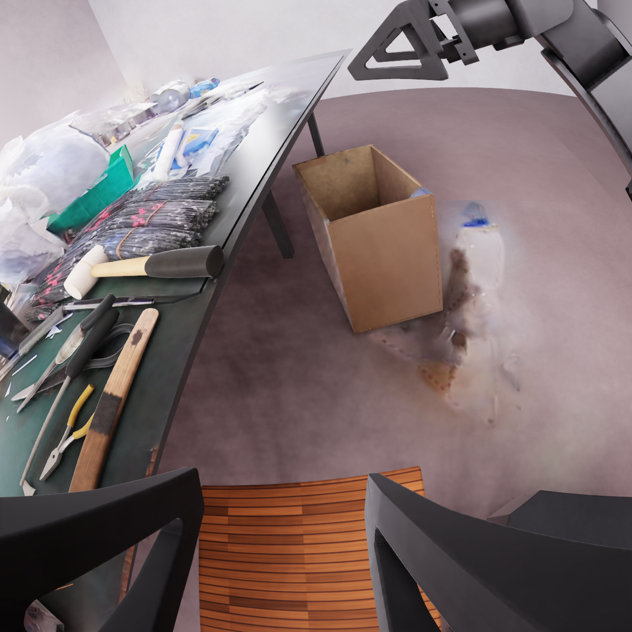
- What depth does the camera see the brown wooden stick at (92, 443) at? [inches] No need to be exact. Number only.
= 9
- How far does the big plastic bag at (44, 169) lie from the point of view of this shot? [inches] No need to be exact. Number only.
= 18
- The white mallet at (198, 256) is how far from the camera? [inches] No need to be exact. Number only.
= 13
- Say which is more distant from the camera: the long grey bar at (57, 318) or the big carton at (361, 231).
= big carton
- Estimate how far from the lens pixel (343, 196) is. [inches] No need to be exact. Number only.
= 49
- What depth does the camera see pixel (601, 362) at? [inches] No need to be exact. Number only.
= 32
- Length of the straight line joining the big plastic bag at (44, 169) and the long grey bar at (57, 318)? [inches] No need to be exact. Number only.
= 14
